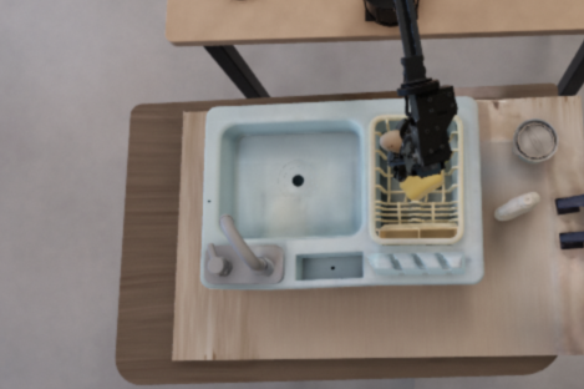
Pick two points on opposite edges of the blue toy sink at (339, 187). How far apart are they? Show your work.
Actual size ≈ 26.4 cm
Opposite edges: (337, 101), (342, 286)
Size in the image = √((342 - 337)² + (286 - 101)²) = 185 px
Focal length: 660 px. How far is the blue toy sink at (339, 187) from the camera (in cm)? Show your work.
Distance from the camera = focal length × actual size / size in the image = 660 × 26.4 / 185 = 94.2 cm
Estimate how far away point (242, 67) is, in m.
1.376
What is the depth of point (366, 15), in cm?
108.5
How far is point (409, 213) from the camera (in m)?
0.948
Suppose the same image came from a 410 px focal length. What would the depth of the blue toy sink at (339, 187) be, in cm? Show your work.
Distance from the camera = focal length × actual size / size in the image = 410 × 26.4 / 185 = 58.5 cm
